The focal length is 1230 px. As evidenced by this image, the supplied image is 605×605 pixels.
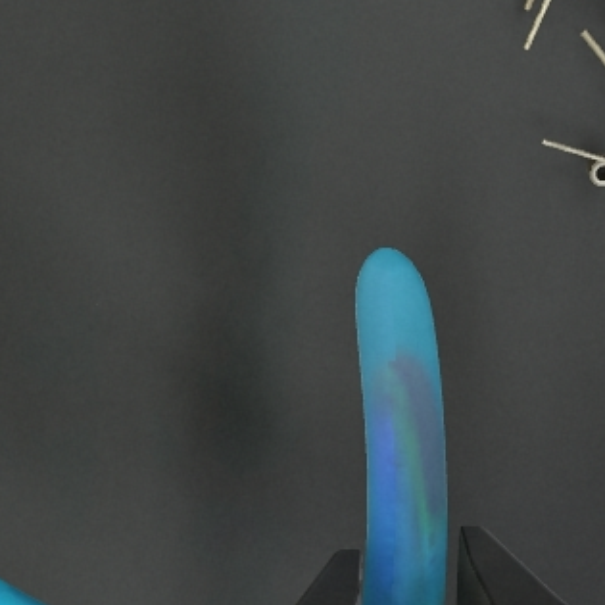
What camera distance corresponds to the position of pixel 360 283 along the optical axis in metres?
0.134

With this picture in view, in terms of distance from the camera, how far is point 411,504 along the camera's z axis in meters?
0.141

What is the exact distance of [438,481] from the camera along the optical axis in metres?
0.142

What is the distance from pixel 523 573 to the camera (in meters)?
0.126

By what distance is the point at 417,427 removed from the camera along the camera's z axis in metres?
0.137

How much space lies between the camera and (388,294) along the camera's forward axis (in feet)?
0.432

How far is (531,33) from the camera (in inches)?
6.87
